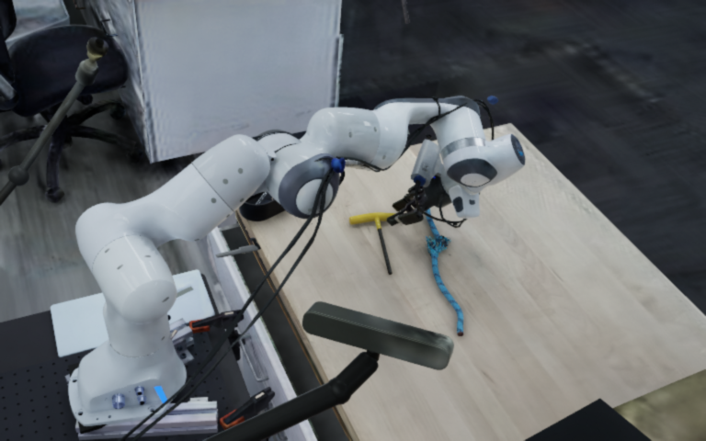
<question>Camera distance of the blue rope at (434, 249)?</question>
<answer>about 171 centimeters</answer>
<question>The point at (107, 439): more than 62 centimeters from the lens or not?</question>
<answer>yes</answer>
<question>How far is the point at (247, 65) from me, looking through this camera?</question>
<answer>about 302 centimeters</answer>
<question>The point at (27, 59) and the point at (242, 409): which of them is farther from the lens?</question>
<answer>the point at (27, 59)</answer>
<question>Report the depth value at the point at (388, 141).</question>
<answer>about 138 centimeters</answer>
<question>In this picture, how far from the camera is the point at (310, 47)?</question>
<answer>about 309 centimeters</answer>
